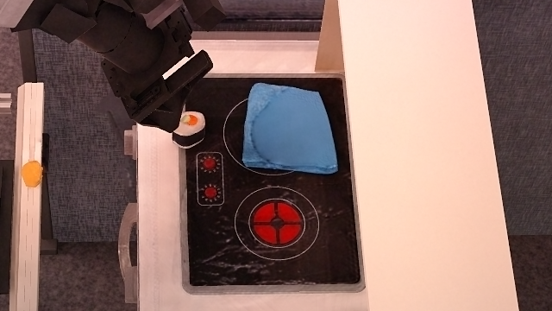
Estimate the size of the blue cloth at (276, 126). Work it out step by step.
Actual size ≈ 9.8 cm
Opposite edges: (245, 123), (332, 132)
Size in pixels = sqrt((332 - 245)^2 + (132 - 123)^2) = 87 px
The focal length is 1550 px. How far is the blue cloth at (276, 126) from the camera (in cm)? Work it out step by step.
Depth = focal length * actual size / size in pixels = 1550 * 9.8 / 87 = 174.6 cm
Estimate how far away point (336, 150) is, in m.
1.731
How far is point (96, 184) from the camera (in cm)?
222.3
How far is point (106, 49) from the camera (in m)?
1.514
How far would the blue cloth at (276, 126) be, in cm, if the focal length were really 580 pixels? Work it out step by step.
Depth = focal length * actual size / size in pixels = 580 * 9.8 / 87 = 65.3 cm
